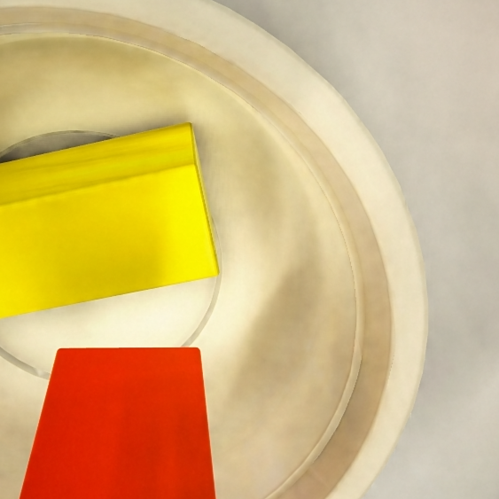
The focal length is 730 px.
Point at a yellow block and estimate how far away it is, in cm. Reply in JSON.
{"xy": [124, 214], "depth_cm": 16.4}
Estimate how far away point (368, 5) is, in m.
0.18
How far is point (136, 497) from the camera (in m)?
0.11
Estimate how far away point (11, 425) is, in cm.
22.0
